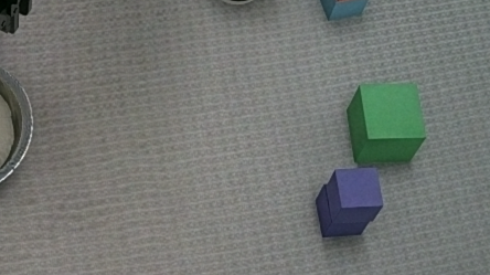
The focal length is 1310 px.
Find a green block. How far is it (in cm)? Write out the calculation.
Pixel: (377, 139)
Edge pixels: (385, 84), (387, 162)
Size in pixels = √((387 − 385)² + (162 − 84)²) = 78 px
Actual size ≈ 7.1 cm
Distance from the camera = focal length × actual size / size in pixels = 1310 × 7.1 / 78 = 119.2 cm
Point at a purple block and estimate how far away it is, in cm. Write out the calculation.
Pixel: (343, 188)
Edge pixels: (327, 197), (381, 193)
Size in pixels = √((381 − 327)² + (197 − 193)²) = 54 px
Actual size ≈ 4.7 cm
Distance from the camera = focal length × actual size / size in pixels = 1310 × 4.7 / 54 = 114.0 cm
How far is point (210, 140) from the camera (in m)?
1.161
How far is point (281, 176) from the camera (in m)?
1.149
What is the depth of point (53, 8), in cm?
121.5
